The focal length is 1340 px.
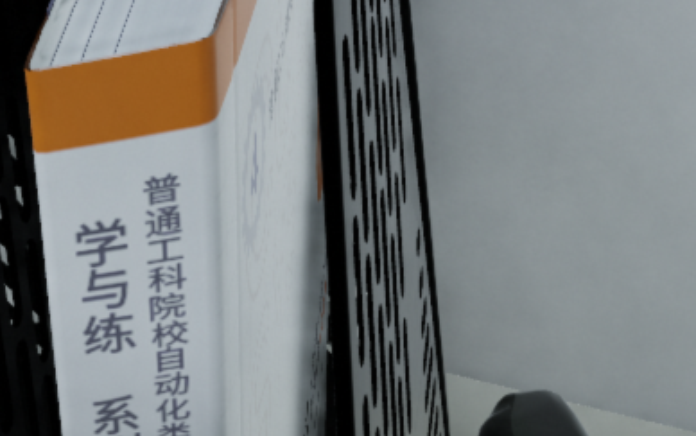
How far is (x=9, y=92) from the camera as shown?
0.287 metres

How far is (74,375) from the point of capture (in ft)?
0.341

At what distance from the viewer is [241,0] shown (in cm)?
9.9

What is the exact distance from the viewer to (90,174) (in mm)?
94

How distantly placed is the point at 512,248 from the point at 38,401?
16.8 centimetres

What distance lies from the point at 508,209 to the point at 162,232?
1.028 feet

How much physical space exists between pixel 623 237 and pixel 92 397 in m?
0.303

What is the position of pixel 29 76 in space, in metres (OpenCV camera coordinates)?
(-0.021, -0.010, 0.089)

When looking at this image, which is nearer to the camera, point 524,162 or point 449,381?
point 524,162

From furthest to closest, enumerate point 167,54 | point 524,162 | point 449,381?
point 449,381, point 524,162, point 167,54

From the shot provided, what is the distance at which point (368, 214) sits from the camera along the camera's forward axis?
248 mm

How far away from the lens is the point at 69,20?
0.310 ft

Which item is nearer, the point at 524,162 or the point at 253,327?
the point at 253,327

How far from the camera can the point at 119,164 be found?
3.68 inches

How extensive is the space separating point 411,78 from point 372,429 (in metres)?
0.102

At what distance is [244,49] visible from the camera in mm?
103

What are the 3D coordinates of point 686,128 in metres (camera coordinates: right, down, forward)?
(0.090, -0.024, 0.361)

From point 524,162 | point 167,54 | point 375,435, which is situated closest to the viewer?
point 167,54

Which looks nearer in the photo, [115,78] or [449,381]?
[115,78]

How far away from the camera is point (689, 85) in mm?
354

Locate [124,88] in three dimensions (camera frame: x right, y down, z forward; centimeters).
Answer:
(-1.5, -0.9, 9.0)

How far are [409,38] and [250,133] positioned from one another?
208 millimetres

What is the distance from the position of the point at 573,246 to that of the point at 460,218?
36 mm
